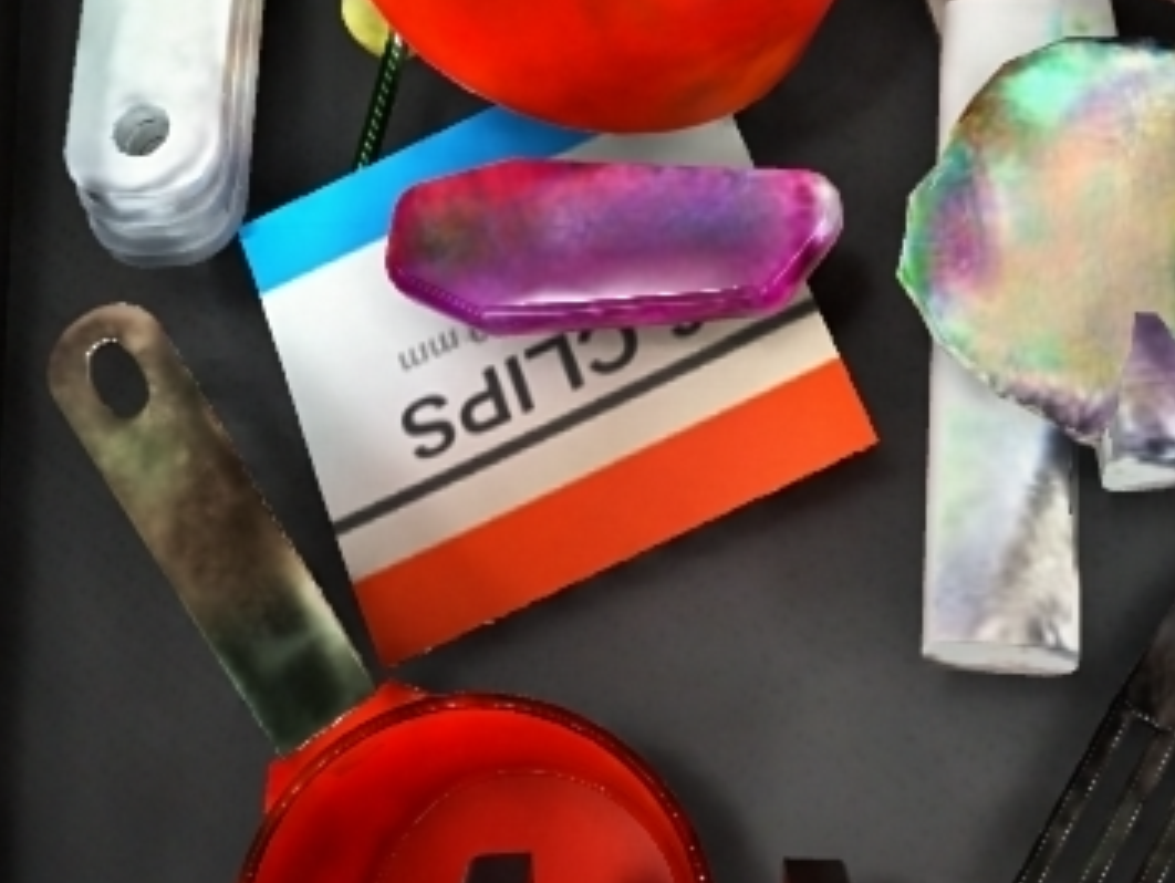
Need the magenta block at pixel (x=489, y=280)'s length. Measure in centimetres. Number only.
5.7
Tell me how wide the magenta block at pixel (x=489, y=280) is. Measure in centimetres. Number only.
2.1
What's the as-the-crow-flies distance from the magenta block at pixel (x=489, y=280) to the iridescent flat disc at pixel (x=1110, y=194)? Measure in centimetres. Number only.
8.0
